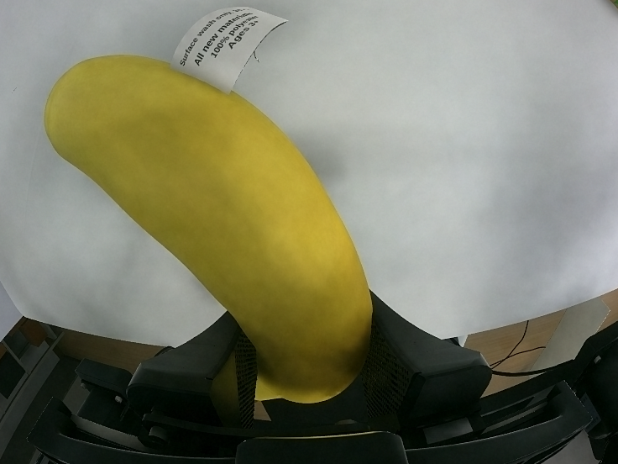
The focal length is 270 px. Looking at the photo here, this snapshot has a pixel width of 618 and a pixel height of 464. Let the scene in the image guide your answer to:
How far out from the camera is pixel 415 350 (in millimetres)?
63

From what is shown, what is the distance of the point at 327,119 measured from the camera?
14.2 centimetres

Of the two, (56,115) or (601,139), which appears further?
(601,139)

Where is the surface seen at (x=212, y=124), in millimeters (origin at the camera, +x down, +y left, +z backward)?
(-23, 21, -53)

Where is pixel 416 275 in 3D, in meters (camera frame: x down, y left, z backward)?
(0.031, -0.078, -0.188)

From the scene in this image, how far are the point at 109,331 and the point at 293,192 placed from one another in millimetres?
331

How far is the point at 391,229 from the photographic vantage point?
0.172 m

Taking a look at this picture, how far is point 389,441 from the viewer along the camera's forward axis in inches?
0.98

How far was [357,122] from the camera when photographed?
0.142 m

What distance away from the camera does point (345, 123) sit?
14.3cm

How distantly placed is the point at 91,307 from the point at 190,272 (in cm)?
16.9

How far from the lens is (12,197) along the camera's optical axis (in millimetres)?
175

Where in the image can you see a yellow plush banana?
(134, 136)

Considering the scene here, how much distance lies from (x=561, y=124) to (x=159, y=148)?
23.1 cm

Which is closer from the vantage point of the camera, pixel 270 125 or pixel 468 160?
pixel 270 125

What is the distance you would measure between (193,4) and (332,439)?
0.190 m

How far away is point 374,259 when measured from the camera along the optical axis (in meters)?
0.183
